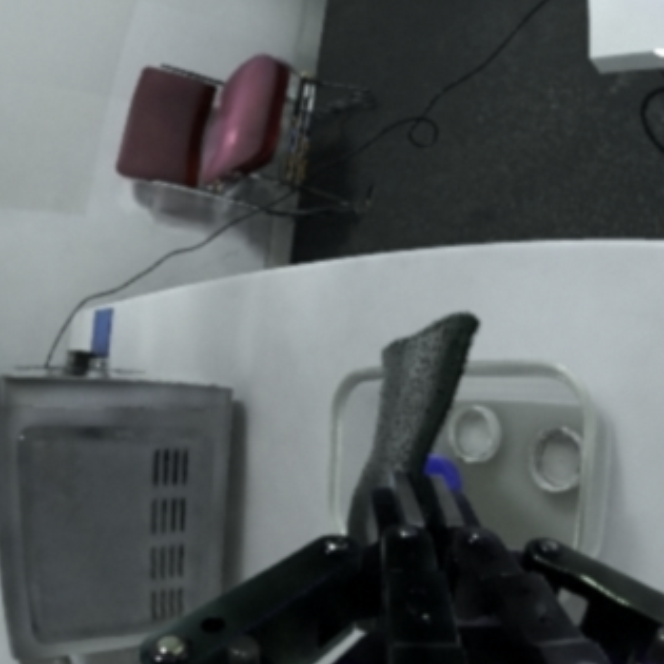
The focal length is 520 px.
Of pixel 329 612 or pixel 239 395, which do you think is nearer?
pixel 329 612

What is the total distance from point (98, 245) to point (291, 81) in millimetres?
914

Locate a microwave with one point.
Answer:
(150, 515)

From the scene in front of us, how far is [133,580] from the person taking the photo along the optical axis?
0.441 metres

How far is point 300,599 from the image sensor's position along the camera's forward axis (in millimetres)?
91

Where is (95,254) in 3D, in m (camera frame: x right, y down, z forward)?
(-0.874, -0.329, 1.807)

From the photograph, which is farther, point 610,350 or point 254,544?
point 254,544

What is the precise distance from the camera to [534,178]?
51.71 inches

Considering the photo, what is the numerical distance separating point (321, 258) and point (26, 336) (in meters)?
1.174

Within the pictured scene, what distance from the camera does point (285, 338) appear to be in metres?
0.482

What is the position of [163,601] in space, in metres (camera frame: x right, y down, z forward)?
(-0.177, 0.272, 0.458)

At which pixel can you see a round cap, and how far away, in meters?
(549,447), 0.248 meters

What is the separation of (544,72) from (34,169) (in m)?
1.713

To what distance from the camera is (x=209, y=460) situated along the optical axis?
500 millimetres

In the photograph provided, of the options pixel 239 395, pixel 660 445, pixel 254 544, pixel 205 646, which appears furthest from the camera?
pixel 239 395

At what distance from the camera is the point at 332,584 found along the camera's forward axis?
0.325 ft

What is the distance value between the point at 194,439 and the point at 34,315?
1524 mm

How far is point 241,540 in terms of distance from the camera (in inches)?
20.11

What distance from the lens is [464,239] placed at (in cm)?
149.3
